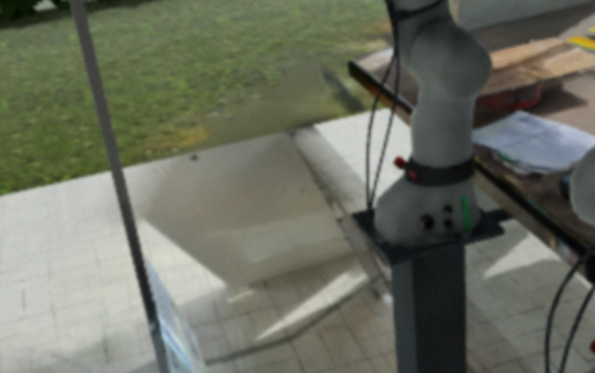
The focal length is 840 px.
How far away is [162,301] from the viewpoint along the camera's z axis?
95.29 inches

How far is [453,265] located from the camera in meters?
1.601

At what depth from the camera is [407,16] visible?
4.585ft

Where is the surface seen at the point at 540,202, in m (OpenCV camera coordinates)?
(0.479, 0.032, 1.656)

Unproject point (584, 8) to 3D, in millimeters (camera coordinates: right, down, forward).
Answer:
(912, -562, 2702)

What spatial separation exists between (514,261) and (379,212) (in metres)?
1.537

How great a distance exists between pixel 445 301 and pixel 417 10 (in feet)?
1.883

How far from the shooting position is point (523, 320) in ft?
8.743

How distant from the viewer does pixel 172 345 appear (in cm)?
223.5

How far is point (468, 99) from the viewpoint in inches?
55.71

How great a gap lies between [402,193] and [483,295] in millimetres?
1377

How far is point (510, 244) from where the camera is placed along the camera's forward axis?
306.9cm

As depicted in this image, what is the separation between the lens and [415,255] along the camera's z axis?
1.510m
